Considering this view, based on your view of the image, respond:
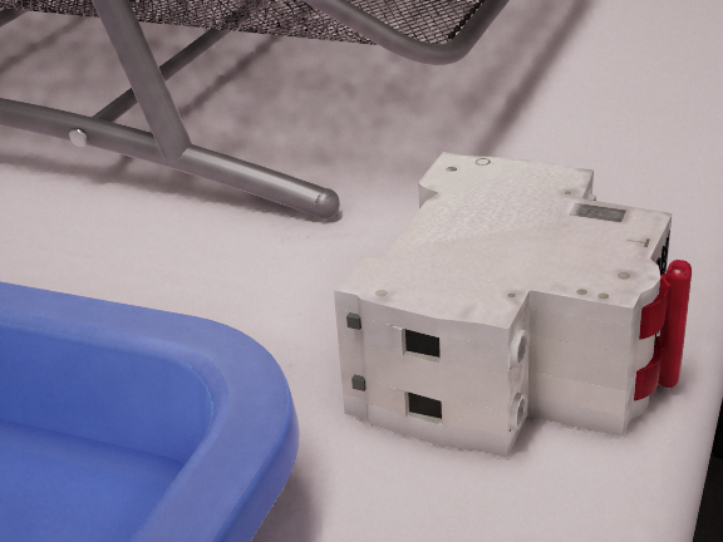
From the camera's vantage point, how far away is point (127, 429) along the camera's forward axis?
262 millimetres

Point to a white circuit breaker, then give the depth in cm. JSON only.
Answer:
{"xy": [475, 266], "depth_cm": 26.4}

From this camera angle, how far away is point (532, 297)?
0.256 metres

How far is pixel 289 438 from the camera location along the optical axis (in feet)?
0.755

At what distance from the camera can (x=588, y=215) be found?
281 millimetres

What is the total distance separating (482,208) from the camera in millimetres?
286

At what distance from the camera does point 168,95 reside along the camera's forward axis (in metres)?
0.361

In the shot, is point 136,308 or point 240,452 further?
point 136,308

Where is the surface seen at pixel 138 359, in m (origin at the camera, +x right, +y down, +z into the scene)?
(-0.049, 0.020, 0.255)

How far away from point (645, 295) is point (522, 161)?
0.067 meters

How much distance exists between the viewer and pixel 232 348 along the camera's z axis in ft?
0.820

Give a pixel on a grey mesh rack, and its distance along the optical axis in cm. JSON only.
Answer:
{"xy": [172, 133], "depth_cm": 36.3}

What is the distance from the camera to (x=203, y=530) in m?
0.205

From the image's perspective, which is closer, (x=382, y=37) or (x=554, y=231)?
(x=554, y=231)

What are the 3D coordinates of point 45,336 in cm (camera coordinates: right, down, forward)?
(-7.2, 1.5, 26.3)

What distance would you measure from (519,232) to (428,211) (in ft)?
0.080

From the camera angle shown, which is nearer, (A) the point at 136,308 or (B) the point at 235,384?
(B) the point at 235,384

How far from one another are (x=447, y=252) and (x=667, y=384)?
0.062 metres

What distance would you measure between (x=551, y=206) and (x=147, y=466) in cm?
11.6
